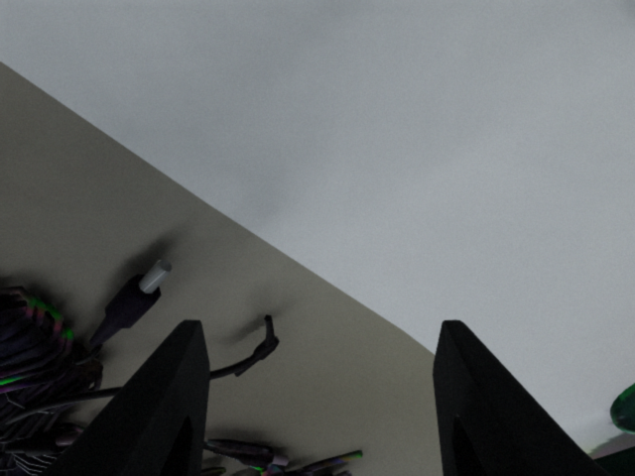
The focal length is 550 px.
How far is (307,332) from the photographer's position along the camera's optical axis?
0.204m

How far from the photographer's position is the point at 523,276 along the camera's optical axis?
0.599ft

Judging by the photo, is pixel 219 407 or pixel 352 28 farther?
pixel 219 407

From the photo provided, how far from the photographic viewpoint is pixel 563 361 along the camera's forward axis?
225 mm

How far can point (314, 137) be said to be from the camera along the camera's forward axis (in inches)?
5.43

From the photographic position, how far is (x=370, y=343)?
21.1 centimetres

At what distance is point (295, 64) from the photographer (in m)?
0.123

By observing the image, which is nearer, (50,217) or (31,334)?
(50,217)

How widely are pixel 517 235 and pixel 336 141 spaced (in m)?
0.068

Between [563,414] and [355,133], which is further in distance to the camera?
[563,414]

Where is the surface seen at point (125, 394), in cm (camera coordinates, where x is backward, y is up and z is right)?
(-6.9, -2.0, -2.4)

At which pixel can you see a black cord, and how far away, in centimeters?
(20,418), 21.6 centimeters

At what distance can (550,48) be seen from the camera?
0.403 feet

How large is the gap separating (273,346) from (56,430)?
0.374 ft

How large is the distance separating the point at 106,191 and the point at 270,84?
5.7cm

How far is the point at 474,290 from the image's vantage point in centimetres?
18.7

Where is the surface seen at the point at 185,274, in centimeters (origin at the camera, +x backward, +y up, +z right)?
(-17.6, -1.2, -4.3)

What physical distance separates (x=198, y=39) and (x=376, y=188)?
0.061 m
